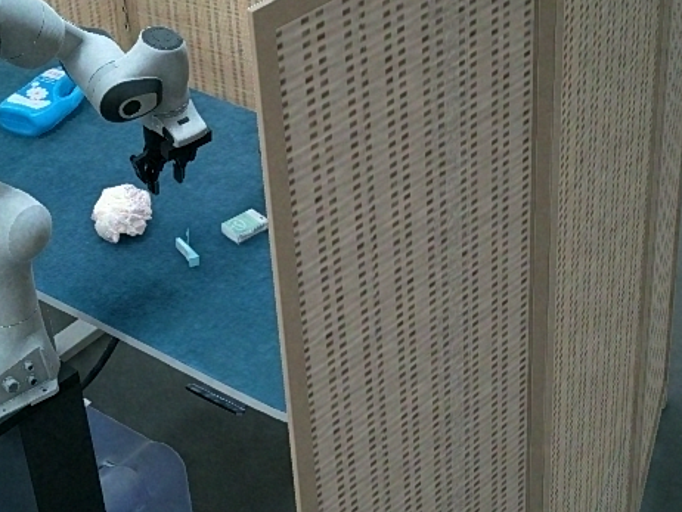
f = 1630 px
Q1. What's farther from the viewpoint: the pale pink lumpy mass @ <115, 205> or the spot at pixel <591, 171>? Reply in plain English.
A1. The pale pink lumpy mass @ <115, 205>, by depth.

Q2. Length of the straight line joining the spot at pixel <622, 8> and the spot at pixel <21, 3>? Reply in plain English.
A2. Straight line: 2.9 ft.

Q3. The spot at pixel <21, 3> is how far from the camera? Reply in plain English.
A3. About 7.9 ft from the camera.

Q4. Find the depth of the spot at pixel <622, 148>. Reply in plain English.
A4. About 8.5 ft.

